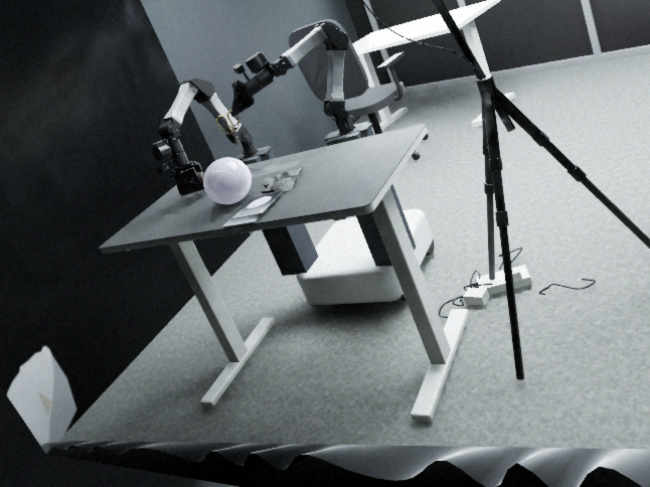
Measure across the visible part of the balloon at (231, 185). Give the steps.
Real size ≈ 16.7 cm
Endpoints: (215, 161), (241, 200)
Size in the image = √((241 - 215)² + (200 - 161)²) = 47 px
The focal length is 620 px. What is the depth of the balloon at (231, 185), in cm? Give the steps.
Distance from the camera = focal length × real size / size in the image = 620 × 16.7 / 47 = 220.3 cm
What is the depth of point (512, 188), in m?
3.296
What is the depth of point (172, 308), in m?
3.565
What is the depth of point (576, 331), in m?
2.148
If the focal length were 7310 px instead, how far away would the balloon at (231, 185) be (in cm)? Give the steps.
Distance from the camera = focal length × real size / size in the image = 7310 × 16.7 / 47 = 2597.4 cm
